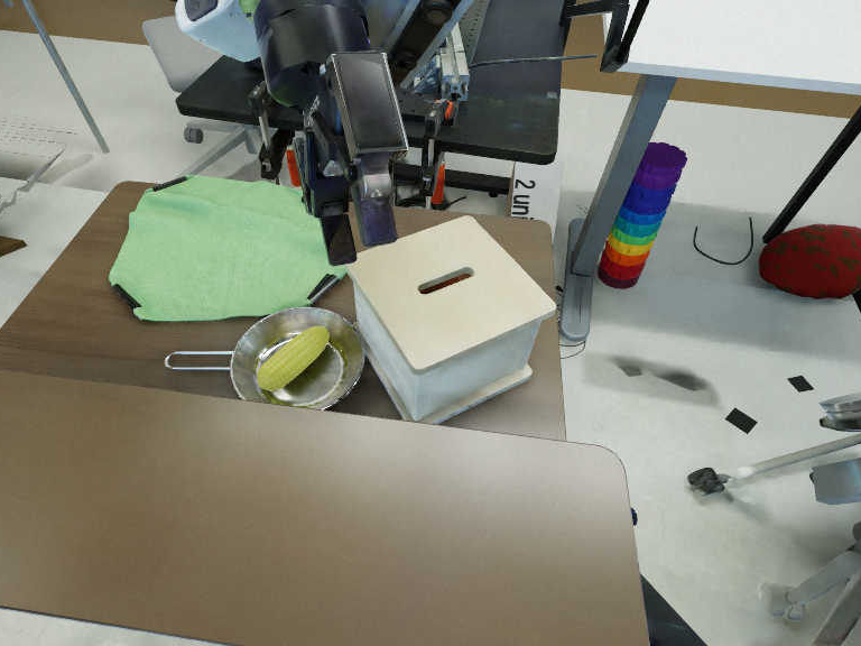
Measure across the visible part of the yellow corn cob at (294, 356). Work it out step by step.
Physical size ≈ 9.1 cm
Edge pixels: (260, 386), (326, 329)
Size in the image = √((326 - 260)² + (386 - 329)²) = 87 px
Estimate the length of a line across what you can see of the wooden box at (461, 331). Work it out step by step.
Physical size ≈ 18.5 cm
Edge pixels: (414, 233), (493, 396)
Size in the image = √((493 - 414)² + (396 - 233)²) = 181 px
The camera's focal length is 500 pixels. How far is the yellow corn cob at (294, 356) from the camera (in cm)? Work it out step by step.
Distance from the camera = focal length · physical size / size in the image = 500 · 9.1 / 87 = 52.3 cm
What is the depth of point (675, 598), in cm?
102.6
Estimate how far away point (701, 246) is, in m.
1.68
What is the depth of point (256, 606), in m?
0.29
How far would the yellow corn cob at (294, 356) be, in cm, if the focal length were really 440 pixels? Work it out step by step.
Distance from the camera = focal length · physical size / size in the image = 440 · 9.1 / 87 = 46.0 cm
